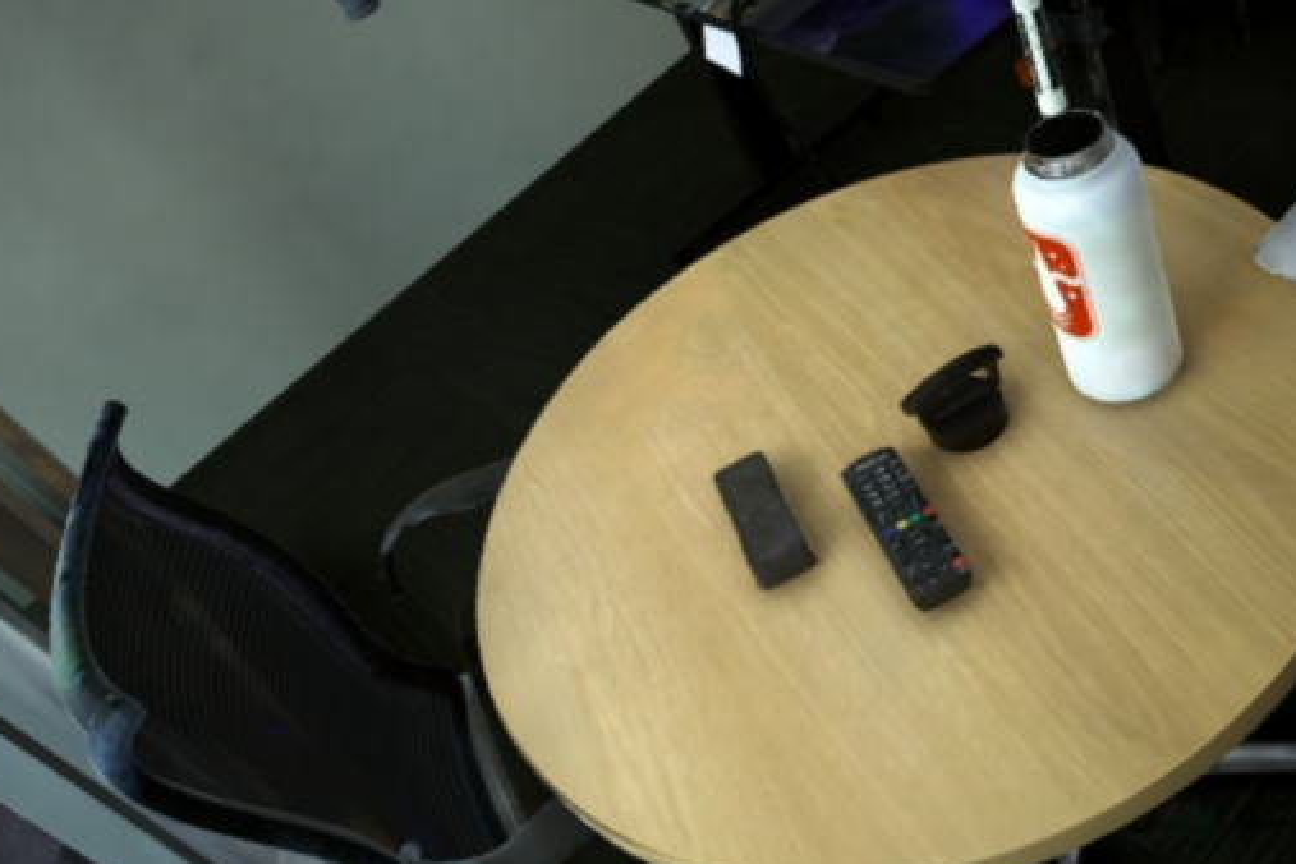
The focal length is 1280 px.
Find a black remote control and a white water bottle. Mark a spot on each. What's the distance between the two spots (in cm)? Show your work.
Black remote control: pixel (924, 578), depth ≈ 93.1 cm
White water bottle: pixel (1100, 241), depth ≈ 89.9 cm
Gap across the image ≈ 27.0 cm
Depth gap = 93.1 - 89.9 = 3.2 cm
Distance = √(gap across the image² + depth gap²) = √(27.0² + 3.2²) = 27.2 cm
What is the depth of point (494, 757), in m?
1.37
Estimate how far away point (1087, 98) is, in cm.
151.8
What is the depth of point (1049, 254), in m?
0.92
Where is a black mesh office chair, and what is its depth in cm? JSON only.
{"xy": [325, 722], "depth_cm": 123.2}
